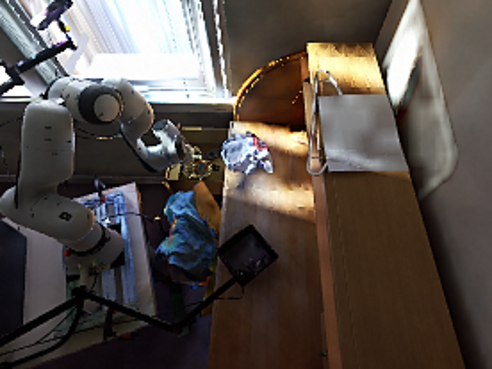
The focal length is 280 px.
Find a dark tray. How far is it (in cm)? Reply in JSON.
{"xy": [254, 248], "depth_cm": 107.0}
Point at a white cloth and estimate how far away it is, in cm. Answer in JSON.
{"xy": [239, 159], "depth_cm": 120.1}
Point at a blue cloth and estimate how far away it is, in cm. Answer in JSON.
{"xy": [196, 246], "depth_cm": 109.1}
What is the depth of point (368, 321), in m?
0.562
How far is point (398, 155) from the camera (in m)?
0.755
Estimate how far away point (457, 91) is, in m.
0.632
